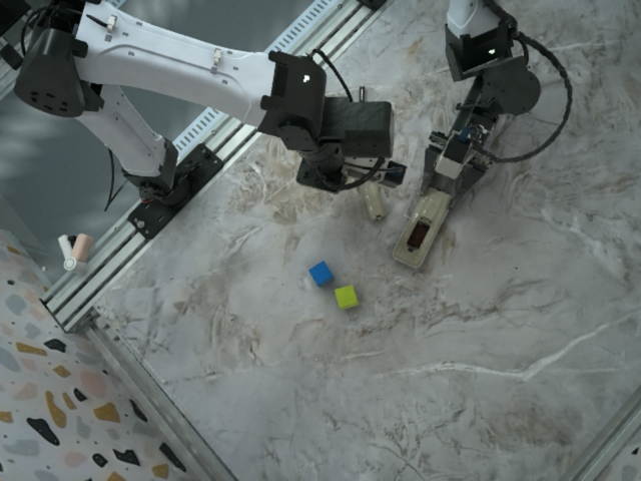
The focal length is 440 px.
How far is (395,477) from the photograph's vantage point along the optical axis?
0.644 meters

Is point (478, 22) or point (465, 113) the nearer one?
point (478, 22)

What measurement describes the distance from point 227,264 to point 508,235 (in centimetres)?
46.5

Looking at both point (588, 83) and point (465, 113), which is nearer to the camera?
point (465, 113)

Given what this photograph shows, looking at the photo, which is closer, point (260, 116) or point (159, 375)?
point (260, 116)

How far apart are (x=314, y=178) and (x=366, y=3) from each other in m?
0.437

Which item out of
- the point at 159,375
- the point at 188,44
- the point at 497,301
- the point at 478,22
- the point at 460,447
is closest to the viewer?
the point at 188,44

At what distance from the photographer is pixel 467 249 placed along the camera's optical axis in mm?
714

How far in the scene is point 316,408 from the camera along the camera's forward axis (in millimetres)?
685

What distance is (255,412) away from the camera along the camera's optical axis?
27.47 inches

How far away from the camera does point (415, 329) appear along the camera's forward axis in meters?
0.694

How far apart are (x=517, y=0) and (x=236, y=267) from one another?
699 mm

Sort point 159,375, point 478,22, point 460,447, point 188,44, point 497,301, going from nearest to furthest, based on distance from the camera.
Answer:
1. point 188,44
2. point 478,22
3. point 460,447
4. point 497,301
5. point 159,375

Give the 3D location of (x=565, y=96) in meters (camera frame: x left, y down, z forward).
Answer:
(-0.411, -0.241, 0.754)

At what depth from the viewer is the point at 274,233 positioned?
0.771 metres

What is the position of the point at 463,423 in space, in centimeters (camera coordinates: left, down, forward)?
(-20.7, 26.6, 64.9)

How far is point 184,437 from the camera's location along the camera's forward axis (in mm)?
750

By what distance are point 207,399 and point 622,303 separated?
2.126ft

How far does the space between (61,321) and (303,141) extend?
1.963 ft

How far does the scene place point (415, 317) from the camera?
698 millimetres

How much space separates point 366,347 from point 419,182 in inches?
11.30

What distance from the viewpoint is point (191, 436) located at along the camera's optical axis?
0.715 meters

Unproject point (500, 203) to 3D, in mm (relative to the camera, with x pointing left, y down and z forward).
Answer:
(-290, -59, 724)
